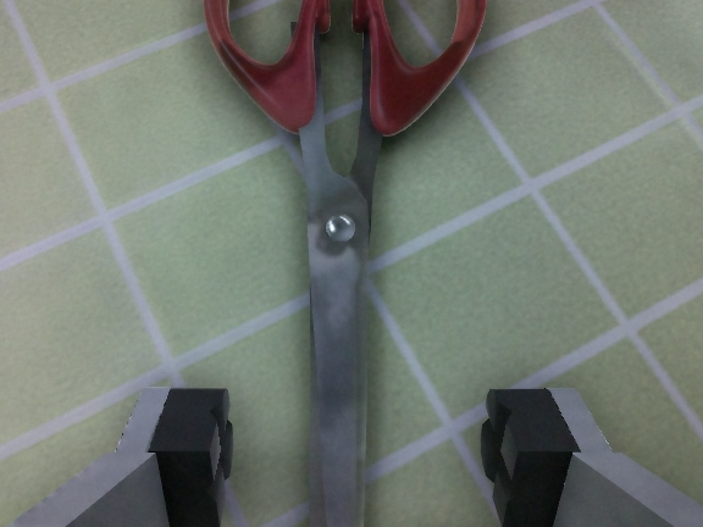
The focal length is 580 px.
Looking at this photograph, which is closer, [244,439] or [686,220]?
[244,439]

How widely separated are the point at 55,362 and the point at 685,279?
14.3cm

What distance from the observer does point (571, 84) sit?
0.504 ft

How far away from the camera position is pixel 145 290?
12.8 cm

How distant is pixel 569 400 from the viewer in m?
0.100

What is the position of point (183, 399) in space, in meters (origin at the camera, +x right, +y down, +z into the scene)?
(-0.028, 0.023, 0.098)

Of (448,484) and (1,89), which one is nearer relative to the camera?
(448,484)

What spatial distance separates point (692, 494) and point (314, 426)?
0.260 ft

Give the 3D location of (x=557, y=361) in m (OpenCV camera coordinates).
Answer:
(0.045, 0.022, 0.131)

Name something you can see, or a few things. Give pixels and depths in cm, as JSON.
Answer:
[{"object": "red handled scissors", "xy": [336, 421], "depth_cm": 11.9}]

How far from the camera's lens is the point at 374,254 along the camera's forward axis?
135 mm

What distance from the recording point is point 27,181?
13.6 cm

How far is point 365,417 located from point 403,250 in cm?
3.9

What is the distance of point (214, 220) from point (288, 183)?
0.065 ft

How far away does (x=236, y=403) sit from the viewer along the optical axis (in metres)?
0.123

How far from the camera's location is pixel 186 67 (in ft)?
0.487

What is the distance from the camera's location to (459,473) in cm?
12.1
